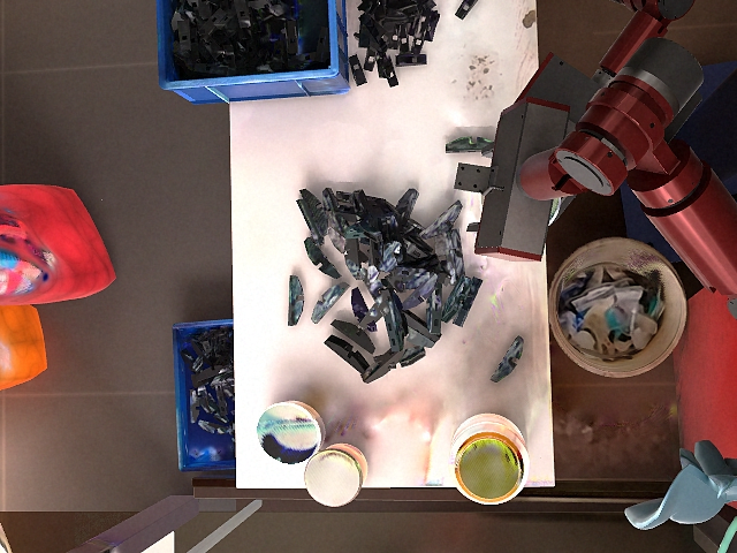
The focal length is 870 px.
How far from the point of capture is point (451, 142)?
1.261 meters

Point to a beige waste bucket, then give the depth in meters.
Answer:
[617, 297], 1.859 meters

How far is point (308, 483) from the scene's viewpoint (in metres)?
1.179

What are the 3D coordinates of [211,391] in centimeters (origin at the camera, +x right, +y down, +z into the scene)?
(-35.5, 25.9, 197.7)

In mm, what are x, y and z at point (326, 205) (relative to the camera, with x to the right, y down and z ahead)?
(-61, -104, 1279)

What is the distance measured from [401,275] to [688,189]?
56.9cm

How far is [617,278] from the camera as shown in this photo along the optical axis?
6.105 feet

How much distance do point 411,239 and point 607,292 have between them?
761 mm

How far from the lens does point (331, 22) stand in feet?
3.857

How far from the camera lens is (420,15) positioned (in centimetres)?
127.2

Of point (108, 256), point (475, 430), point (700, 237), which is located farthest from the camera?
point (108, 256)

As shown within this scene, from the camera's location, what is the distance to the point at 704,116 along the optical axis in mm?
1664

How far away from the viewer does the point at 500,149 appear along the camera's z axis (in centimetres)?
87.3

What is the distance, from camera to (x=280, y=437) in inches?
47.87

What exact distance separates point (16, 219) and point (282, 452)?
84.6 cm

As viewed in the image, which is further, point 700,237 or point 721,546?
point 721,546

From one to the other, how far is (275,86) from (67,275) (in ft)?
2.540

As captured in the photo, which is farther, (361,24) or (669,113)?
(361,24)
